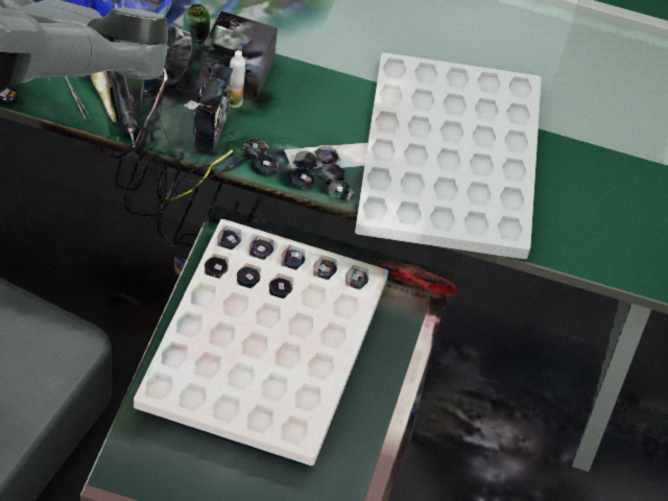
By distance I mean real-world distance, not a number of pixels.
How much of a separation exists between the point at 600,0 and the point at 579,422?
965mm

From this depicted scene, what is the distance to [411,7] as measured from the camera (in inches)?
148.82

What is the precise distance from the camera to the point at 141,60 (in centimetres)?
300.9

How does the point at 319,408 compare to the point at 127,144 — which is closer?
the point at 319,408

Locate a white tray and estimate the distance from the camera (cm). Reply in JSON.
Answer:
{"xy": [270, 377], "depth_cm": 324.8}

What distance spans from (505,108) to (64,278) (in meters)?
1.211

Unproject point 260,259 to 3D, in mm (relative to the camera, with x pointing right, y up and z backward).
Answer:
(-143, -17, -3412)

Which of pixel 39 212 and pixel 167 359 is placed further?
pixel 39 212

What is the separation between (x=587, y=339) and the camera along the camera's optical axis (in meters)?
4.199

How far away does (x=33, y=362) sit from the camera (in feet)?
12.102

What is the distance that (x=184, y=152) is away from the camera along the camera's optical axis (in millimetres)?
3459

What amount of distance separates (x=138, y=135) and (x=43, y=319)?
527mm

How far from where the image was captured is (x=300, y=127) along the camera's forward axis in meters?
3.530

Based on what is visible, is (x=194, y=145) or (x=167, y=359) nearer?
(x=167, y=359)

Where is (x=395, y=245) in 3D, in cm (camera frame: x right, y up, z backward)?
(15.1, 1.2, -432.7)

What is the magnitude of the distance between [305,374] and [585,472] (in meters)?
0.987

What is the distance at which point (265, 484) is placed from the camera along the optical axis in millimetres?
3152

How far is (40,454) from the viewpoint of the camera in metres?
3.608
